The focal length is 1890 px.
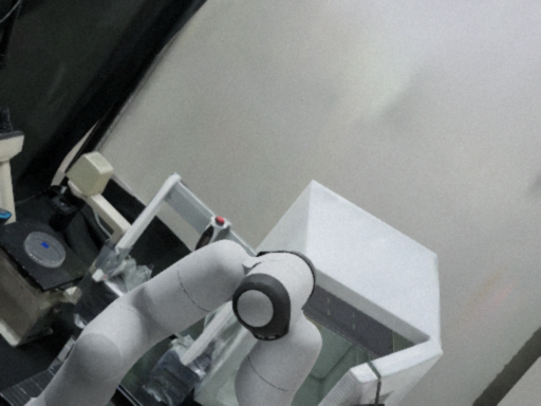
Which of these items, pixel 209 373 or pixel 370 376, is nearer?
pixel 370 376

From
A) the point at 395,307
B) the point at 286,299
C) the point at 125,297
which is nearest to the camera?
the point at 286,299

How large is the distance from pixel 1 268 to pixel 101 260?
0.27 metres

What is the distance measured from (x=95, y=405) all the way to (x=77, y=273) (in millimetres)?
708

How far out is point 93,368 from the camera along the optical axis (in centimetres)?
337.4

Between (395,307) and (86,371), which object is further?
(395,307)

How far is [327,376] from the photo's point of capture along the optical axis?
430.2 centimetres

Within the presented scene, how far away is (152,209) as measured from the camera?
13.086 ft

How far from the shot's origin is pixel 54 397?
11.536 feet

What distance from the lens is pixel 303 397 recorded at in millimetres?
4226

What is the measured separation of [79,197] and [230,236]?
35.4 centimetres

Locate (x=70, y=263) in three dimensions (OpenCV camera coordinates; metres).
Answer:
(-0.444, 0.135, 4.185)

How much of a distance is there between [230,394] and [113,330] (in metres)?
0.73

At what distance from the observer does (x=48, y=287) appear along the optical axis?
4.07 metres

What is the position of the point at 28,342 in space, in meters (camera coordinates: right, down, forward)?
(-0.538, 0.308, 4.189)

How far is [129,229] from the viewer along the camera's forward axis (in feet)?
13.14

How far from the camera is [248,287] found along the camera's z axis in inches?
128.08

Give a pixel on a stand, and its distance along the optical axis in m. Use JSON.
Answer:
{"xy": [126, 277], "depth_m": 4.096}
